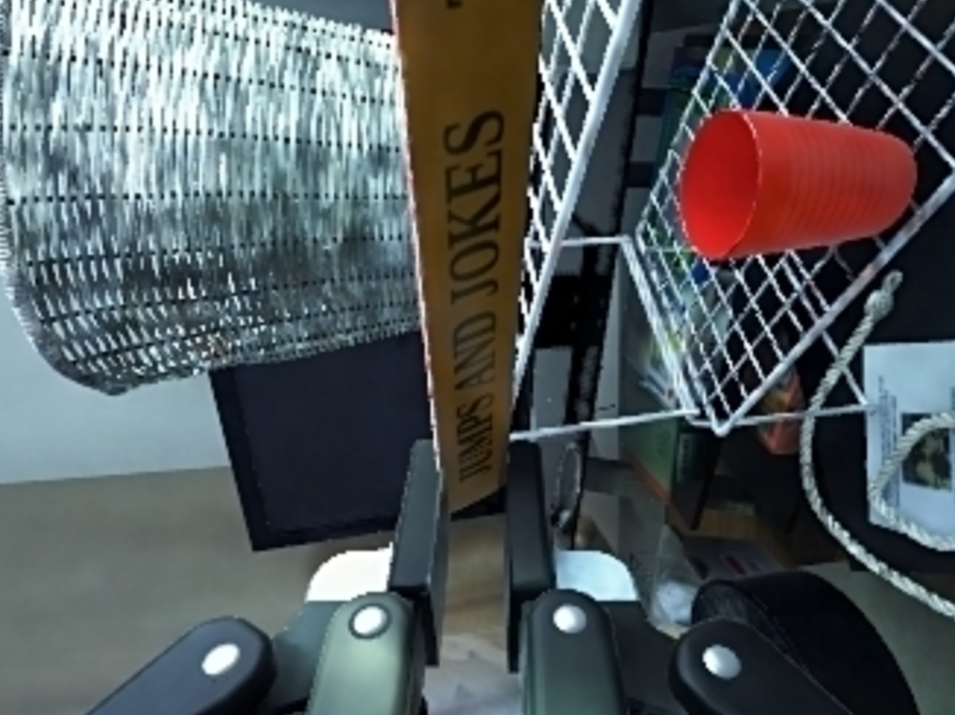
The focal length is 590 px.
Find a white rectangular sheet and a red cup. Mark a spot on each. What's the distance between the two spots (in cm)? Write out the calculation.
White rectangular sheet: at (933, 379), depth: about 51.2 cm
Red cup: at (751, 156), depth: about 34.1 cm
Difference in the image plane: about 26.8 cm
Depth difference = 51.2 - 34.1 = 17.1 cm
Straight-line distance = sqrt(difference in the image plane^2 + depth difference^2) = sqrt(26.8^2 + 17.1^2) = 31.8 cm
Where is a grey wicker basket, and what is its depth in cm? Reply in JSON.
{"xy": [268, 180], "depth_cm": 33.7}
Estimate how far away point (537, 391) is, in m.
1.478
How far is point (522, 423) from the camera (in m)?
1.304
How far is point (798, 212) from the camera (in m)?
0.289
